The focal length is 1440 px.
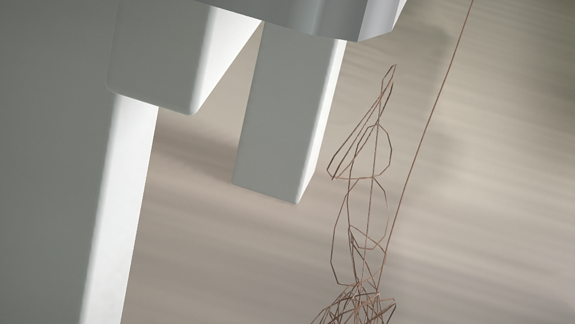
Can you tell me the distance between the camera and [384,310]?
13.83 inches

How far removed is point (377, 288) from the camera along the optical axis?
36.4cm

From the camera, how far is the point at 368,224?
14.68 inches

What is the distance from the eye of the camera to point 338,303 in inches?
14.13

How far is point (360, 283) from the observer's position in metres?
0.363

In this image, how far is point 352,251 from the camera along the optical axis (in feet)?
1.346

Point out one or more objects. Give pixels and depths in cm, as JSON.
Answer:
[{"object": "thin copper wire", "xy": [377, 315], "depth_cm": 35.2}]

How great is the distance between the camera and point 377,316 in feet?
1.203

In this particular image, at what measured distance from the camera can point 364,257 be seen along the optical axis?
37.0 cm

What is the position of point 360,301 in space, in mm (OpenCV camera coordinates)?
(19, 35, 367)
